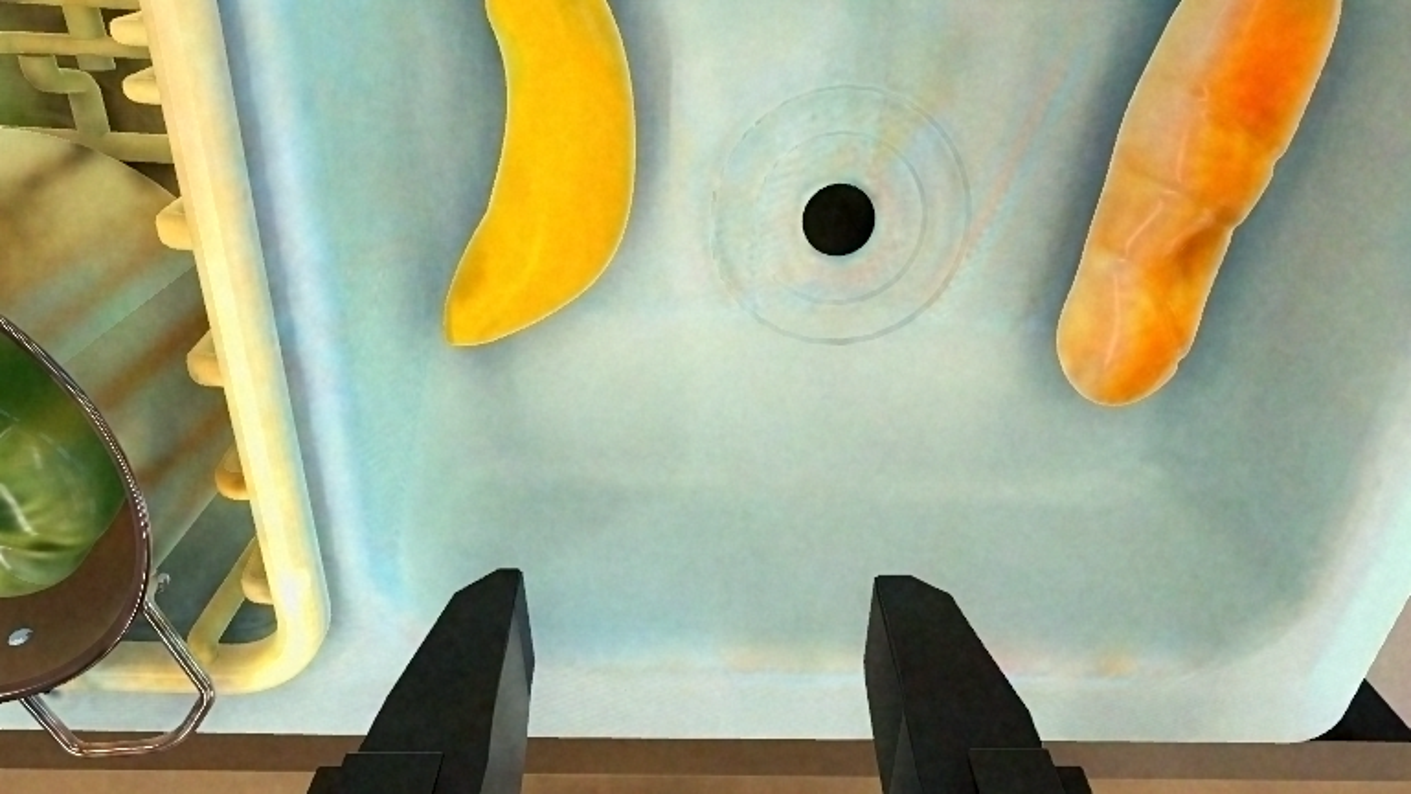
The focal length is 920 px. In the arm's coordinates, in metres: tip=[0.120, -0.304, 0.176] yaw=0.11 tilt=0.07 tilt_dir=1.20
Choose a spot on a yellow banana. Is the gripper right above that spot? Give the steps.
Yellow banana: pixel (564, 173)
Spot straight below the gripper: (690, 362)
Error right in the picture ~ -0.025 m
Error up in the picture ~ 0.057 m
Picture right, in the arm's axes = (cos(yaw), sin(yaw)) = (cos(0.11), sin(0.11)) = (0.994, 0.110)
Picture up, in the arm's axes = (-sin(yaw), cos(yaw)) = (-0.110, 0.994)
Move = error right * picture right + error up * picture up = -0.025 * (0.994, 0.110) + 0.057 * (-0.110, 0.994) = (-0.031, 0.054) m
New position = tip + move = (0.120, -0.304) + (-0.031, 0.054) = (0.089, -0.250) m
Length of the move = sqrt((-0.031)**2 + 0.054**2) = 0.062 m
Lined up (within 0.02 m)? 0.062 >= 0.02, so no
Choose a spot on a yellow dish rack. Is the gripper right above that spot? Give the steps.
Yellow dish rack: pixel (278, 482)
Spot straight below the gripper: (690, 362)
Error right in the picture ~ -0.076 m
Error up in the picture ~ 0.010 m, ignoring height (the point only appears below the landing spot because of the viewpoint)
Picture right, in the arm's axes = (cos(yaw), sin(yaw)) = (cos(0.11), sin(0.11)) = (0.994, 0.110)
Picture up, in the arm's axes = (-sin(yaw), cos(yaw)) = (-0.110, 0.994)
Move = error right * picture right + error up * picture up = -0.076 * (0.994, 0.110) + 0.010 * (-0.110, 0.994) = (-0.077, 0.002) m
New position = tip + move = (0.120, -0.304) + (-0.077, 0.002) = (0.043, -0.302) m
Length of the move = sqrt((-0.077)**2 + 0.002**2) = 0.077 m
Lined up (within 0.02 m)? 0.077 >= 0.02, so no
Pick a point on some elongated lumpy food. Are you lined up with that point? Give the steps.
Elongated lumpy food: pixel (1127, 309)
Spot straight below the gripper: (690, 362)
Error right in the picture ~ 0.094 m
Error up in the picture ~ 0.025 m
Picture right, in the arm's axes = (cos(yaw), sin(yaw)) = (cos(0.11), sin(0.11)) = (0.994, 0.110)
Picture up, in the arm's axes = (-sin(yaw), cos(yaw)) = (-0.110, 0.994)
Move = error right * picture right + error up * picture up = 0.094 * (0.994, 0.110) + 0.025 * (-0.110, 0.994) = (0.091, 0.035) m
New position = tip + move = (0.120, -0.304) + (0.091, 0.035) = (0.211, -0.269) m
Length of the move = sqrt(0.091**2 + 0.035**2) = 0.097 m
Lined up (within 0.02 m)? 0.097 >= 0.02, so no
